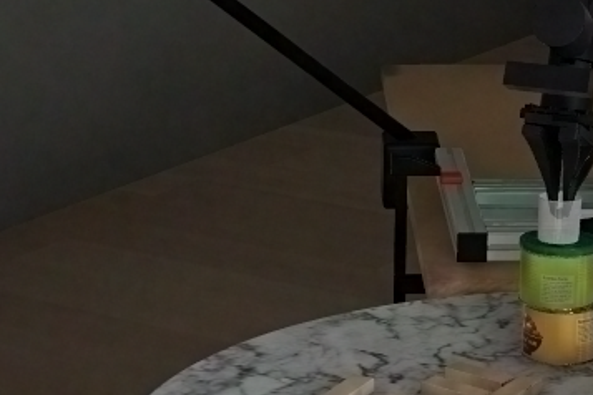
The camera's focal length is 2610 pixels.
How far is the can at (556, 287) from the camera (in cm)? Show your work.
True size ≈ 6.0 cm
Edge pixels: (555, 311), (559, 257)
Size in pixels = √((559 − 555)² + (311 − 257)²) = 54 px
Distance = focal length × true size / size in pixels = 2610 × 6.0 / 54 = 290.0 cm
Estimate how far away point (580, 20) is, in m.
2.67
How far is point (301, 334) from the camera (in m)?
2.90
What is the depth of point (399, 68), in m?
4.24
